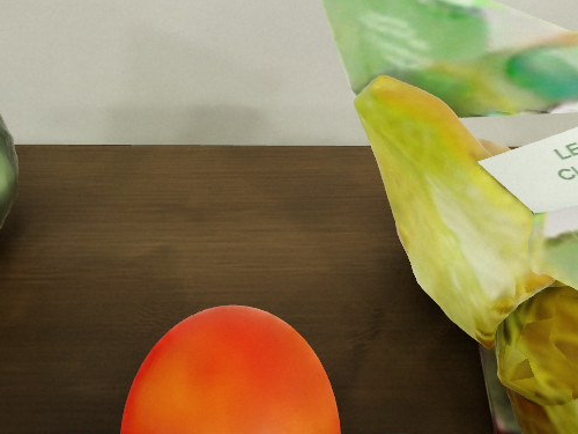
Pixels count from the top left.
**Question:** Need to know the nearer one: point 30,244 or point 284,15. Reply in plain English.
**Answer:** Checking point 30,244 against point 284,15, the one with less depth is point 30,244.

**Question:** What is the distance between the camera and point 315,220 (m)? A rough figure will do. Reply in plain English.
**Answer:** Point 315,220 is at a depth of 0.28 metres.

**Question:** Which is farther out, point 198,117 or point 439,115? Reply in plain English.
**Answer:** Depth comparison of point 198,117 and point 439,115: the farther is point 198,117.

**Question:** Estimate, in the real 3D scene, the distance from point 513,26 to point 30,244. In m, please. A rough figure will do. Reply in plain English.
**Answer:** distance from point 513,26 to point 30,244 is roughly 0.19 metres

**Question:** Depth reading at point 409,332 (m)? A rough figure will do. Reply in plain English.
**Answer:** The depth of point 409,332 is 0.24 metres.

